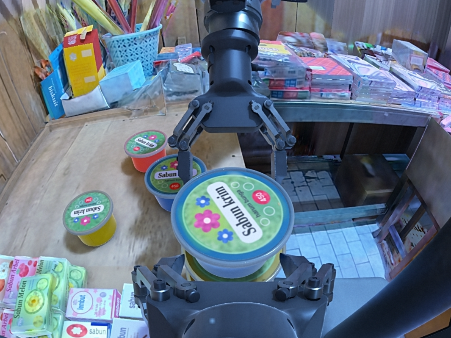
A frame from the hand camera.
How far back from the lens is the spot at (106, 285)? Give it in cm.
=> 37.1
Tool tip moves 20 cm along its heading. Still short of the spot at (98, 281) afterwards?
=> No.
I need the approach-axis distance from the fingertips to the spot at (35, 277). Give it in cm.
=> 5.0
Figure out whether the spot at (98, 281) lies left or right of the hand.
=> left
